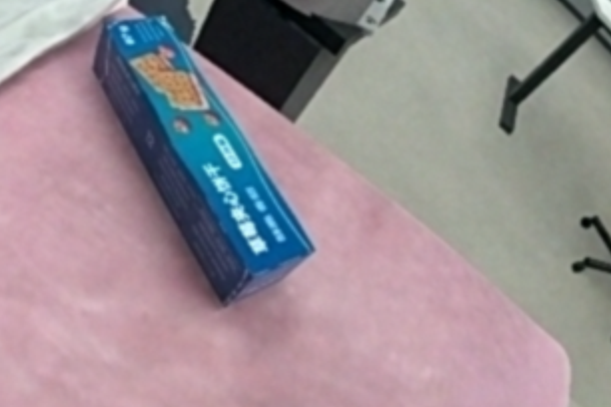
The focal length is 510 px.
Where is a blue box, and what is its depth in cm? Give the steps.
Pixel: (126, 58)
Opposite edges: (149, 176), (237, 125)
Apparent span = √((237 − 149)² + (176 − 125)²) = 102 px
Physical span ≈ 6.8 cm
Distance = focal length × physical span ÷ apparent span = 510 × 6.8 ÷ 102 = 34.0 cm
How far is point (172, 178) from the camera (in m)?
0.312
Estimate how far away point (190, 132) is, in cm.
31.0
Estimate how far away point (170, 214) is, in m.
0.329
